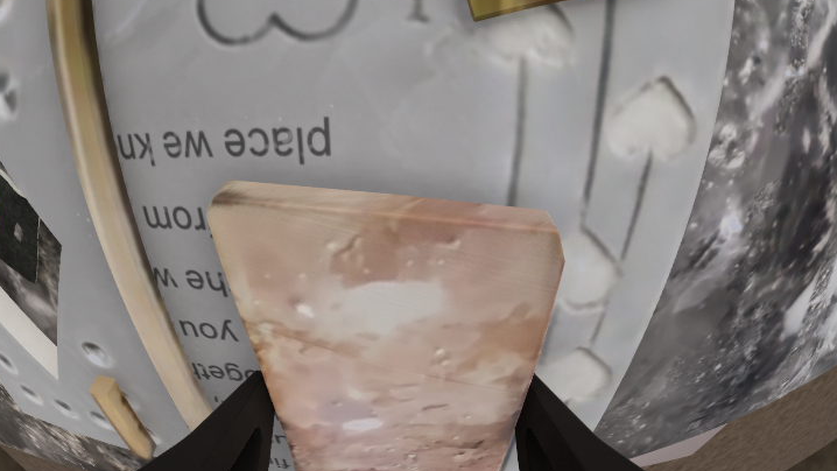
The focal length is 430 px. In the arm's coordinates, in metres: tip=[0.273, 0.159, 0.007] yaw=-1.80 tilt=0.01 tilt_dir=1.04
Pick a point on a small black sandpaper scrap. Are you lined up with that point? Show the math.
Small black sandpaper scrap: pixel (4, 241)
Where the gripper would land: (394, 363)
Offset right in the image ~ -0.145 m
Offset up in the image ~ 0.027 m
Image right, in the arm's axes = (cos(yaw), sin(yaw)) = (cos(-1.80), sin(-1.80)) = (-0.227, -0.974)
Image up, in the arm's axes = (-sin(yaw), cos(yaw)) = (0.974, -0.227)
Move = offset right * image right + offset up * image up = -0.145 * (-0.227, -0.974) + 0.027 * (0.974, -0.227) = (0.059, 0.135) m
Goal = tip + move = (0.273, 0.159) + (0.059, 0.135) = (0.332, 0.294) m
Distance to move = sqrt(0.059**2 + 0.135**2) = 0.147 m
Lined up (within 0.02 m)? 0.147 >= 0.02, so no
